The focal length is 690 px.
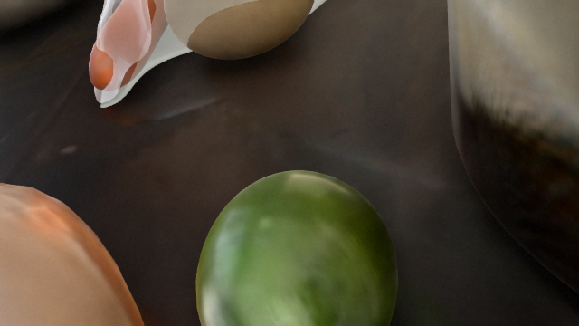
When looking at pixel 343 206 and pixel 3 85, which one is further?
pixel 3 85

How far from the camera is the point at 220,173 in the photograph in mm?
231

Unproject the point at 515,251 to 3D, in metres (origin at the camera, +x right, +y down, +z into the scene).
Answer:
(0.059, 0.023, 0.181)

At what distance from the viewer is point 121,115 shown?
27.3 centimetres

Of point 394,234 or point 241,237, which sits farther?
point 394,234

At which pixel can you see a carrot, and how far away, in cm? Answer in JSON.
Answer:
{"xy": [101, 63], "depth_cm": 26.7}

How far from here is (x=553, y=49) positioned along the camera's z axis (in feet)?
0.423

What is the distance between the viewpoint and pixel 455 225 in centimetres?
19.3

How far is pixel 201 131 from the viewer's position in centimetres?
25.4

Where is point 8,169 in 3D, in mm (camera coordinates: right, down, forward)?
(-104, 2, 256)

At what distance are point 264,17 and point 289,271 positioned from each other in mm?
153

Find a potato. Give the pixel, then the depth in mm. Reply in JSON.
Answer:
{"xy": [259, 20], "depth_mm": 267}

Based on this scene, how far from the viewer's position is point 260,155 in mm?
236

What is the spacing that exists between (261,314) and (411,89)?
138mm

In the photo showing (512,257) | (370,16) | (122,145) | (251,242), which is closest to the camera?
(251,242)

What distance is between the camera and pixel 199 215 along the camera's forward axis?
216 mm

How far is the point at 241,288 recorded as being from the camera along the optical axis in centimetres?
13.8

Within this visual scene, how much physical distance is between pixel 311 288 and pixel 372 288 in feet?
0.049

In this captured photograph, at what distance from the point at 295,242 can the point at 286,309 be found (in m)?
0.013
